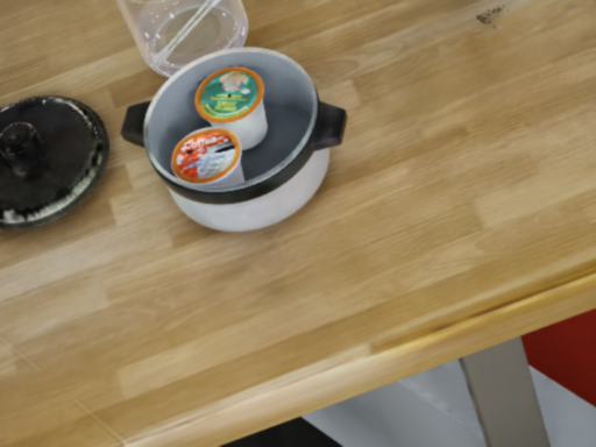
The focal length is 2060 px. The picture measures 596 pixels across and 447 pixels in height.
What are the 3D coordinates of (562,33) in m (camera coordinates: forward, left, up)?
(1.489, -0.191, 0.138)

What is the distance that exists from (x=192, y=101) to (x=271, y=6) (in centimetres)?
12.2

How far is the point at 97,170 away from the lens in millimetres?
1503

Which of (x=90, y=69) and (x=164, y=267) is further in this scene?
(x=90, y=69)

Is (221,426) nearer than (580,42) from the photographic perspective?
Yes

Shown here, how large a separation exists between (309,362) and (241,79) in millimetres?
223

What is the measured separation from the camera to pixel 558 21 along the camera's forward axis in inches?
58.90

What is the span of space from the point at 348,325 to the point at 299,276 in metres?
0.056

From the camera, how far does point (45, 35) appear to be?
5.274ft

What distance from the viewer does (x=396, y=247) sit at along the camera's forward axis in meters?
1.414

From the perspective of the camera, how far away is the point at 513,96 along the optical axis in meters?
1.466

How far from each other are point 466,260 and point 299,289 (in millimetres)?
116

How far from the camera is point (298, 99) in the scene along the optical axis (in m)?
1.488

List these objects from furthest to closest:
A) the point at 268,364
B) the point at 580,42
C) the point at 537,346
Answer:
1. the point at 537,346
2. the point at 580,42
3. the point at 268,364

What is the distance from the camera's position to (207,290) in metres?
1.430

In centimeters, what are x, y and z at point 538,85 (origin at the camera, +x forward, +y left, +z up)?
(146.6, -17.1, 9.8)

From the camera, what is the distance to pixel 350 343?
54.20 inches
